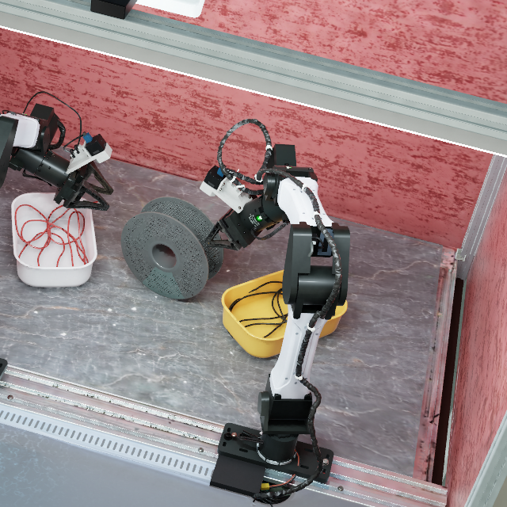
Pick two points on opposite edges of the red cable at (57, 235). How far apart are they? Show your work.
Real span: about 13.0 cm
Edge pixels: (18, 235), (81, 235)
Span in pixels = 81 - 18 = 63 px
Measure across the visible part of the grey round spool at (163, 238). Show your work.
Real span: about 18.7 cm
Edge pixels: (138, 213), (206, 281)
Span in pixels = sqrt((206 - 138)^2 + (281 - 213)^2) = 96 px
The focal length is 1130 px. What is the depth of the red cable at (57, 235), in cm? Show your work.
Depth = focal length * real span / span in pixels = 1130 * 13.0 / 63 = 233.2 cm
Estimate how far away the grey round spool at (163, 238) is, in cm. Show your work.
Depth = focal length * real span / span in pixels = 1130 * 18.7 / 96 = 220.1 cm
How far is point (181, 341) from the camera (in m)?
2.190
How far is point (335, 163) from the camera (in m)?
2.527
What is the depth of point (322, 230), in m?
1.720
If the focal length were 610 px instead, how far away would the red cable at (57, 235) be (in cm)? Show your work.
Depth = focal length * real span / span in pixels = 610 * 13.0 / 63 = 125.9 cm
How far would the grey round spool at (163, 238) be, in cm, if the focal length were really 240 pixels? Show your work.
Depth = focal length * real span / span in pixels = 240 * 18.7 / 96 = 46.8 cm
